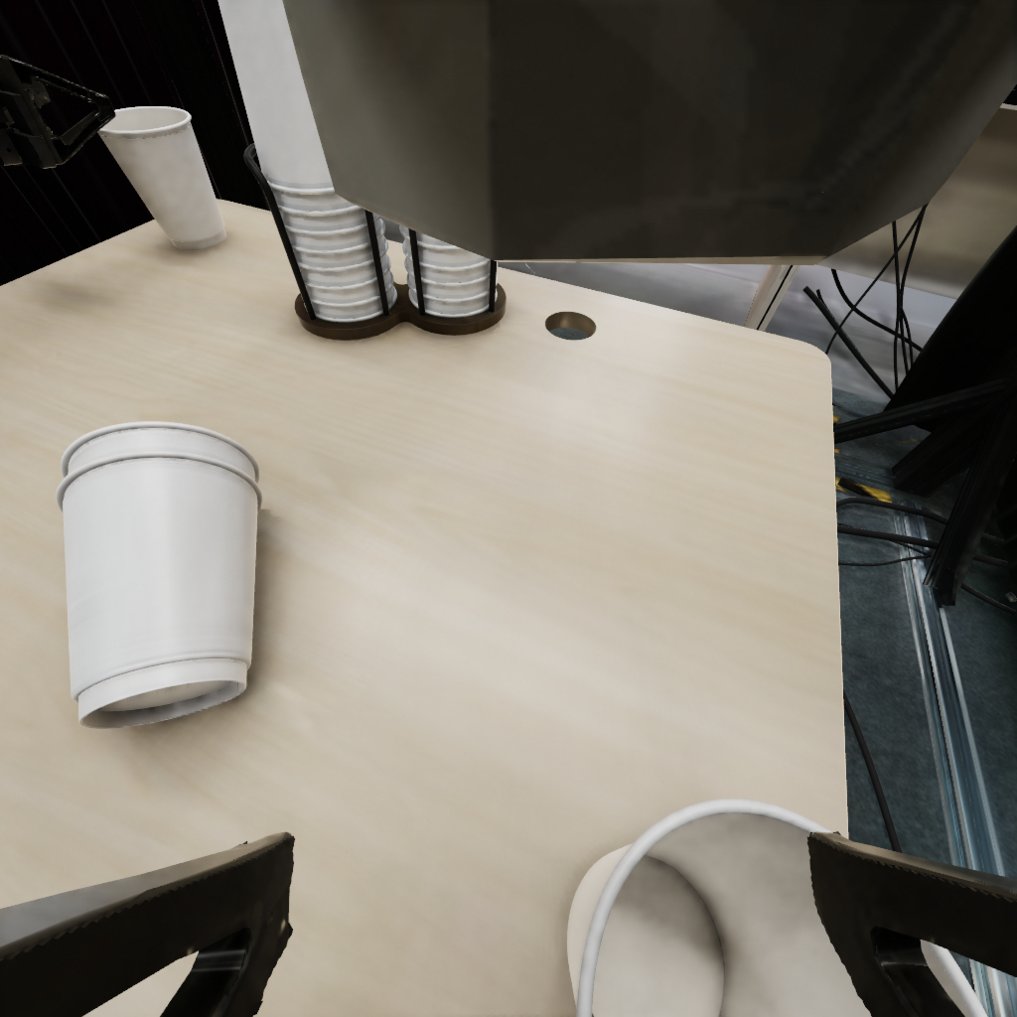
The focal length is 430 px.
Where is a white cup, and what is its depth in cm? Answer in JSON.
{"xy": [171, 597], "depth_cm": 18.8}
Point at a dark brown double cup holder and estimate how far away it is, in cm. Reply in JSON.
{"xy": [403, 302], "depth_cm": 43.1}
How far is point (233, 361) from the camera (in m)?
0.387
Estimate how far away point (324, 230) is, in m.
0.346
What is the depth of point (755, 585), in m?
0.275
